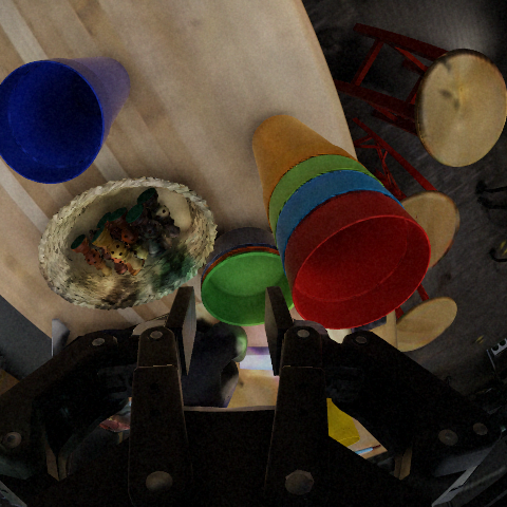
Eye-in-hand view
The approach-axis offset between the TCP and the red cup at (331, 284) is 0.076 m.
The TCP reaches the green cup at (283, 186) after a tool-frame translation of 0.036 m right, 0.042 m up and 0.084 m forward.
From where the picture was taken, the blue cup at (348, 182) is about 0.177 m away.
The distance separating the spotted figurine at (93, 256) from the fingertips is 0.317 m.
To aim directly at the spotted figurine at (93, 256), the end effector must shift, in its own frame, down.
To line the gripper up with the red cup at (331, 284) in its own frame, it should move 0.073 m right and 0.026 m down.
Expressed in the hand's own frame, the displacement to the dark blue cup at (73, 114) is 0.159 m left, 0.109 m up and 0.185 m forward.
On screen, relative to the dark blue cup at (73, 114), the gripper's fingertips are lower.
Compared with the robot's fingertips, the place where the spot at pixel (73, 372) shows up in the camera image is lower.
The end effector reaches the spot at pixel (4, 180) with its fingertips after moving 0.290 m left, 0.046 m up and 0.225 m forward.
